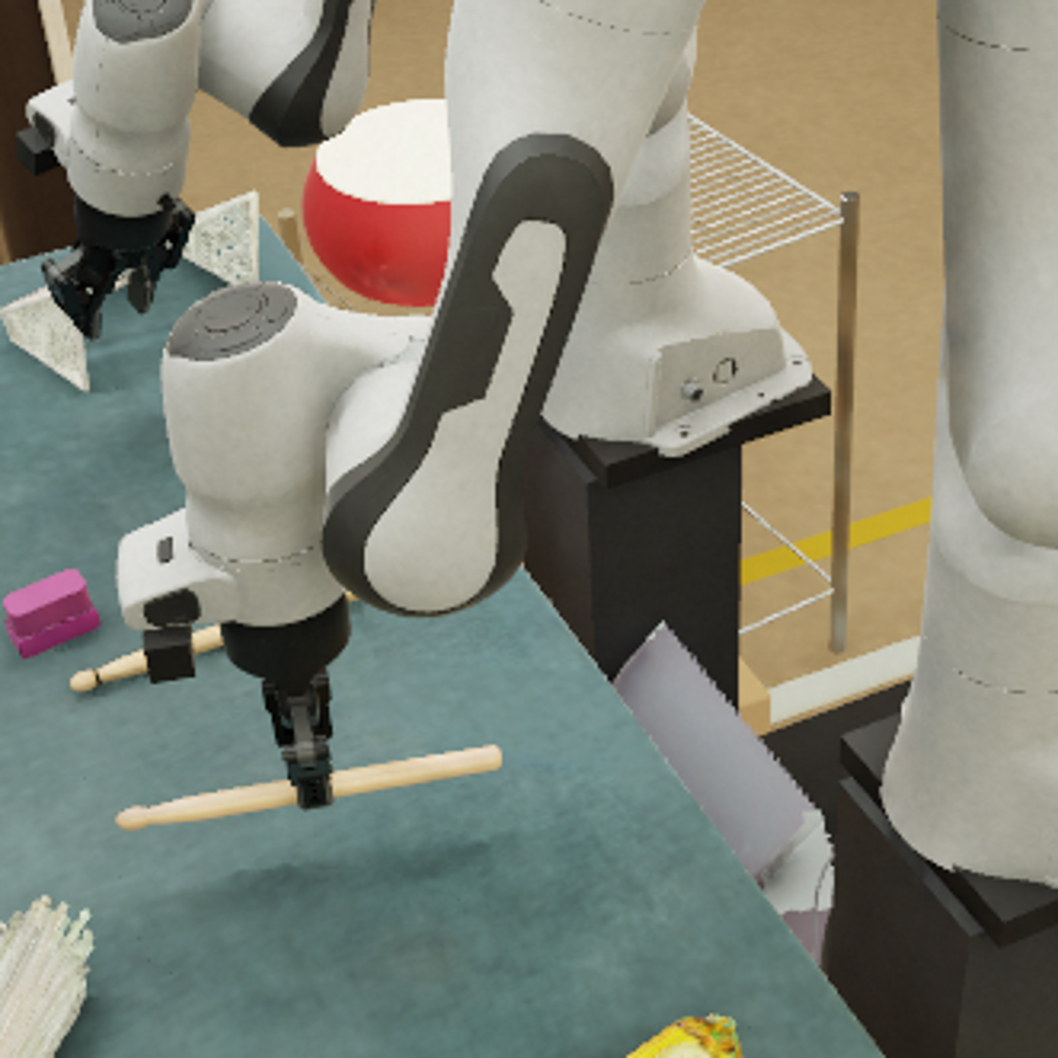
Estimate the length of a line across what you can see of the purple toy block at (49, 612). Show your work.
Real span ≈ 6.6 cm
Edge pixels: (6, 632), (89, 595)
Apparent span = √((89 - 6)² + (632 - 595)²) = 91 px
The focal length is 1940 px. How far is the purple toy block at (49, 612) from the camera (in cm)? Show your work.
Depth = focal length · real span / apparent span = 1940 · 6.6 / 91 = 140.7 cm
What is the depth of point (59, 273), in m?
1.48
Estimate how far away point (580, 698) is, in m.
1.33
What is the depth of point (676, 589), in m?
1.63
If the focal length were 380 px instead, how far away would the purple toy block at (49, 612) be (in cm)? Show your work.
Depth = focal length · real span / apparent span = 380 · 6.6 / 91 = 27.6 cm
